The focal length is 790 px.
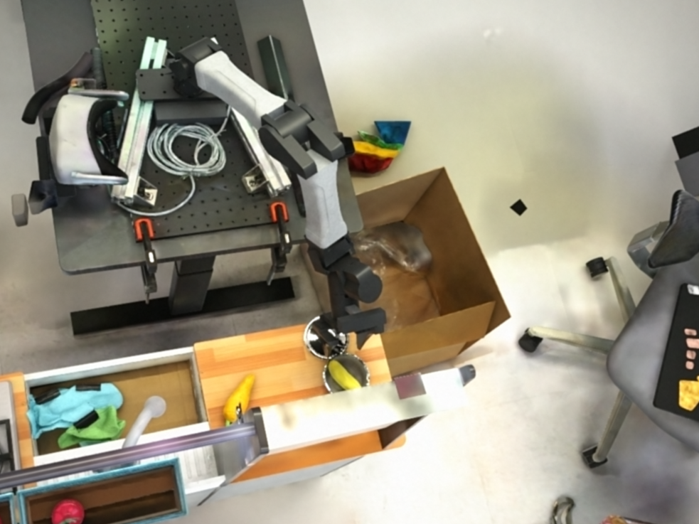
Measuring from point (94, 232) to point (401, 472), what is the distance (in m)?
1.15

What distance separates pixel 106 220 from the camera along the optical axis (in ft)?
4.99

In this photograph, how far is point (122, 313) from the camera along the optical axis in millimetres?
2140

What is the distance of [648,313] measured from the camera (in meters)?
2.03

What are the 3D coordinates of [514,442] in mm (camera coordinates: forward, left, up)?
(2344, -488, -534)

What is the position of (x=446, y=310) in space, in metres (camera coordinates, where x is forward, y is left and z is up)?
(2.371, -0.291, -0.144)

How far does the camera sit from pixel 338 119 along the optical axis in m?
2.58

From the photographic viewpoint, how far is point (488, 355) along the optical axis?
7.945 feet

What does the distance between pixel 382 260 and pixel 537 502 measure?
84.1 cm

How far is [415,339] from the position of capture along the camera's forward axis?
6.686 feet

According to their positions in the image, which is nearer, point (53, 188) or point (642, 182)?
point (53, 188)

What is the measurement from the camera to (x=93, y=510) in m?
1.37

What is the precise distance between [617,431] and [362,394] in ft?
4.55

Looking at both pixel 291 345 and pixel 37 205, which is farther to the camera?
pixel 291 345

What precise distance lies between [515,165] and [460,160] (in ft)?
0.67

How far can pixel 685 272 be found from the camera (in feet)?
6.92

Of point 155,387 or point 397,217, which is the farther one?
point 397,217
